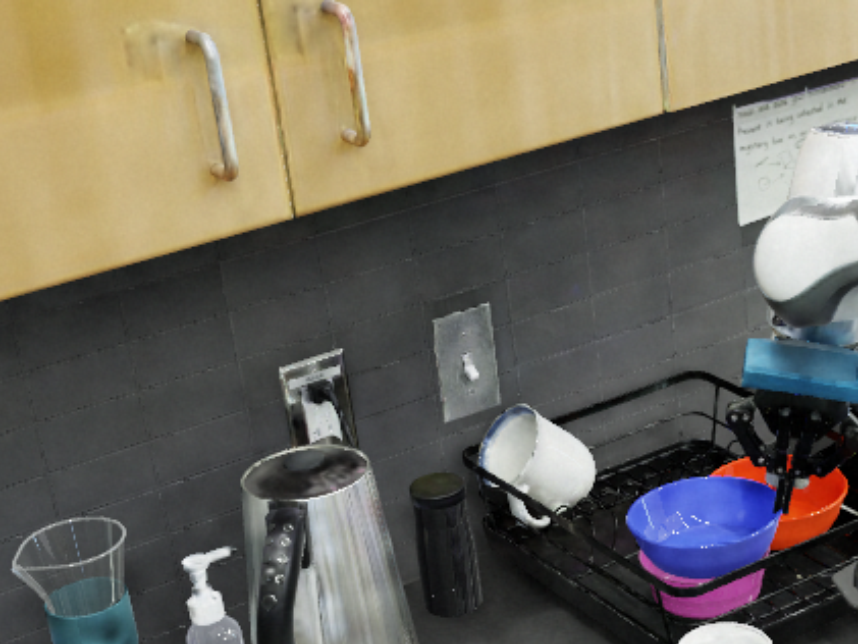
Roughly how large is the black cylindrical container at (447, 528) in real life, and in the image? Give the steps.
Physical span: about 14.3 cm
Edges: (435, 473), (455, 617)
Apparent span = sqrt((455 - 435)^2 + (617 - 473)^2) = 145 px
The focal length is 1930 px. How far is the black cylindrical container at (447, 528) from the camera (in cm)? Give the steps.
Depth = focal length * physical span / apparent span = 1930 * 14.3 / 145 = 190.3 cm
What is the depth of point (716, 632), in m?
1.613
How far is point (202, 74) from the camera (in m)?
1.363
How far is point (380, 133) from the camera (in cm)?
145.7
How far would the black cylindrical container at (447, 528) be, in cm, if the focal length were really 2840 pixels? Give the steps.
Depth = focal length * physical span / apparent span = 2840 * 14.3 / 145 = 280.1 cm
